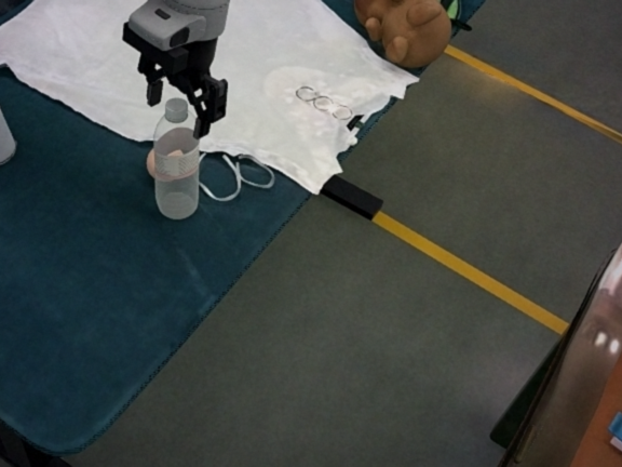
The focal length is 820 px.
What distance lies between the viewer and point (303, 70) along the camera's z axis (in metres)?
1.56

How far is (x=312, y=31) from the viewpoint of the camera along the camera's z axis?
1637 mm

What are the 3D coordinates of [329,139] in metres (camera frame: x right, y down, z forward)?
(0.034, -0.167, 1.455)

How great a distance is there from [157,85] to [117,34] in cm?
46.6

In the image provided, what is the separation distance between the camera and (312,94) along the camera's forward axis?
1527 mm

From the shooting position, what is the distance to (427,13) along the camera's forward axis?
4.976 feet

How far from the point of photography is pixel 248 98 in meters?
1.50

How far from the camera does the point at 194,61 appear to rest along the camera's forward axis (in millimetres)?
1065

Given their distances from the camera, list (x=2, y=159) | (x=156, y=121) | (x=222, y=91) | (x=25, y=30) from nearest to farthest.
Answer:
1. (x=222, y=91)
2. (x=2, y=159)
3. (x=156, y=121)
4. (x=25, y=30)

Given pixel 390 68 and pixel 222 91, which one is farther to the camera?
pixel 390 68

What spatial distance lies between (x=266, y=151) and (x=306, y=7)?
430 millimetres

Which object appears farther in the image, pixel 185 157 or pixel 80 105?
pixel 80 105

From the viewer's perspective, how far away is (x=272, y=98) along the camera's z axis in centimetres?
150.5

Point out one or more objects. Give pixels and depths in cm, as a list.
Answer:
- clear water bottle (170, 135): 117.3 cm

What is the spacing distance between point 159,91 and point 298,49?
19.45 inches

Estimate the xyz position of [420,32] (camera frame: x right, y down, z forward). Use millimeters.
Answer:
(205, -376, 1536)

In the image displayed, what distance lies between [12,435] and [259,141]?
795 mm

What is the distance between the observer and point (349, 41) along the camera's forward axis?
5.341 ft
